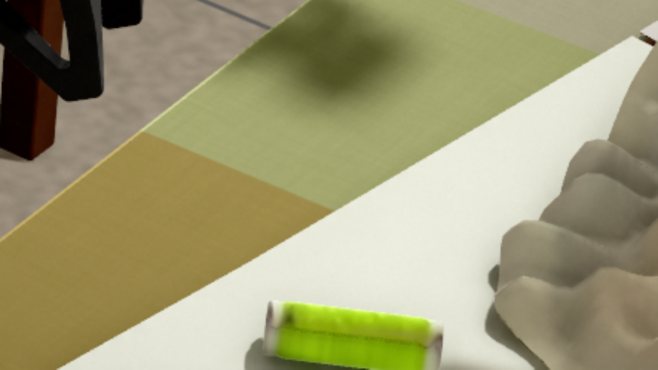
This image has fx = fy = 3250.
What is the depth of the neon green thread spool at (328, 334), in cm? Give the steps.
True size ≈ 6.5 cm
Edges: (264, 327), (442, 349)
Size in the image = √((442 − 264)² + (349 − 327)²) = 179 px
Distance = focal length × true size ÷ size in the image = 3250 × 6.5 ÷ 179 = 118.0 cm
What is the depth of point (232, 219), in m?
1.278
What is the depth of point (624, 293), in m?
1.220
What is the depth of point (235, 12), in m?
2.804
